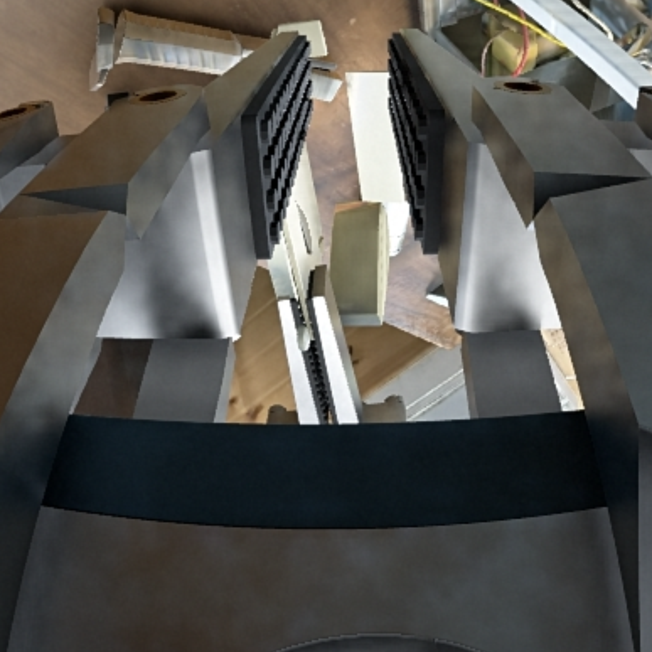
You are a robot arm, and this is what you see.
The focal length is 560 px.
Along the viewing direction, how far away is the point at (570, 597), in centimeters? Approx. 1.5 cm.
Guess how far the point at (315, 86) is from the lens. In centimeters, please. Approx. 37.9 cm.
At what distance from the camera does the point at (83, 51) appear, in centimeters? Approx. 31.9 cm.
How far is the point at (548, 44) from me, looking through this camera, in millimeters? Approx. 331 mm.
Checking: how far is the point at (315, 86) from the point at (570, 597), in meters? Approx. 0.407 m.
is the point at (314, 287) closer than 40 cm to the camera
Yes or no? Yes.
